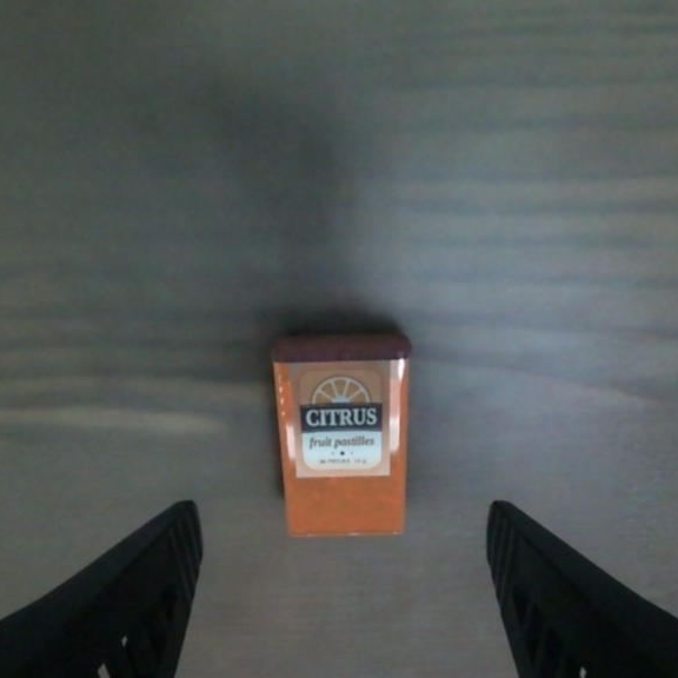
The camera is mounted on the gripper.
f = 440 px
Q1. How far ahead, along the approach direction, is the surface at (151, 499) from the gripper fingers?
A1. about 47 mm

Q2. How far ahead, along the approach direction, is the surface at (531, 244) from the gripper fingers?
A2. about 55 mm

Q3. How far ahead, along the approach direction, is the surface at (70, 416) from the gripper fingers?
A3. about 49 mm

Q4. Give the lateral move that would center the gripper on the surface at (531, 244).
A4. right 53 mm

Q5. Which direction, left or right, aligns the end effector with the surface at (151, 499)?
A5. left

Q6. Should the end effector go left or right so it's aligned with the surface at (70, 416)?
A6. left

